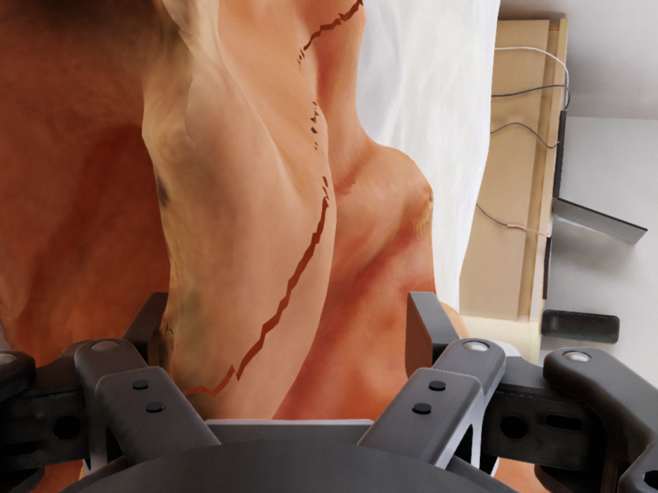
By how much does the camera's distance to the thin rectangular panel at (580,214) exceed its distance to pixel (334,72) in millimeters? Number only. 1794
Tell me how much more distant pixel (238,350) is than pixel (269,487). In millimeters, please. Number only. 83
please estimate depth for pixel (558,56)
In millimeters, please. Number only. 1968
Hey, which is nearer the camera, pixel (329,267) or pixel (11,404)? pixel (11,404)
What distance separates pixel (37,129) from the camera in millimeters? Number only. 189
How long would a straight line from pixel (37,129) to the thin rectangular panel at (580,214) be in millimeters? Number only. 2033
